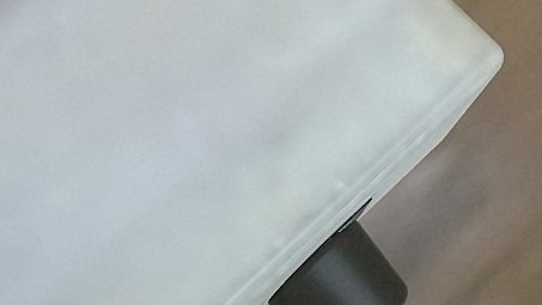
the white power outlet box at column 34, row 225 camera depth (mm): 148
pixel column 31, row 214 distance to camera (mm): 149
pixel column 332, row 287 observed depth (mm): 167
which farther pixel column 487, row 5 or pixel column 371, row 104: pixel column 487, row 5
